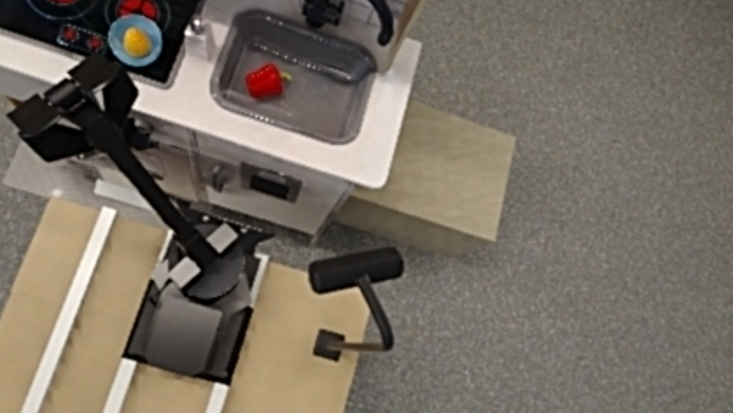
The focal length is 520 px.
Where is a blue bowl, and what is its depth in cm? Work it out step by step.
Position in the image: (118, 32)
Edge pixels: (116, 21), (154, 59)
Apparent size = √((154 − 116)² + (59 − 21)²) = 54 px
True size ≈ 8.5 cm
Distance from the camera = focal length × true size / apparent size = 520 × 8.5 / 54 = 81.9 cm
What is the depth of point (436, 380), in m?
1.42
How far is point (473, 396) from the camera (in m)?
1.43
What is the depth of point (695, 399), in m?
1.56
